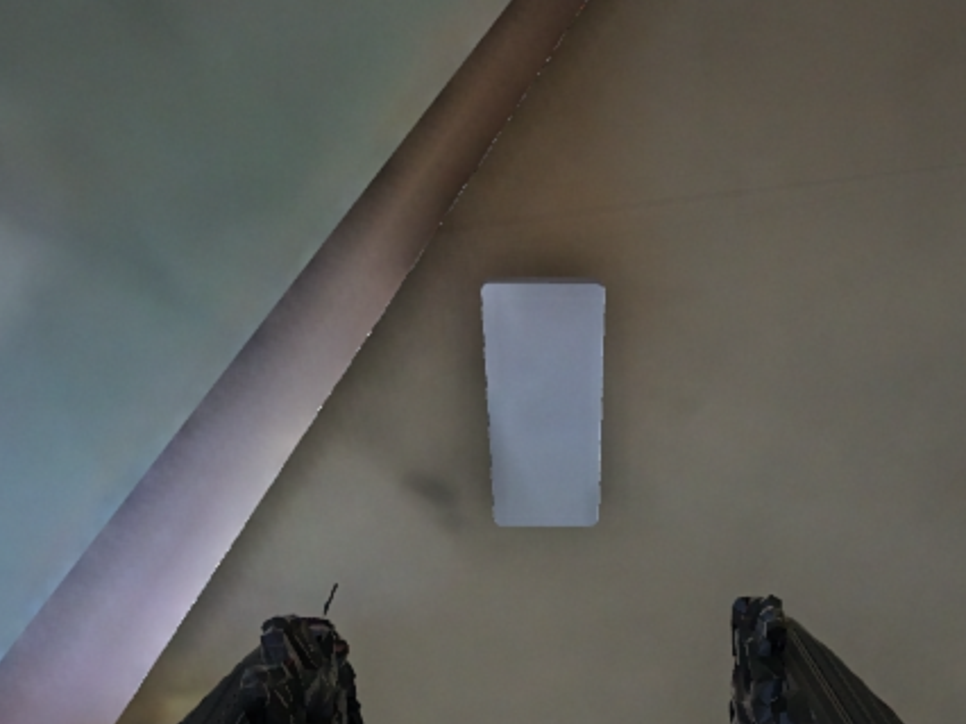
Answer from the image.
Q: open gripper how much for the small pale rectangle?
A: 1.2 cm
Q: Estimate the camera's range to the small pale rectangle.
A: 14.0 cm
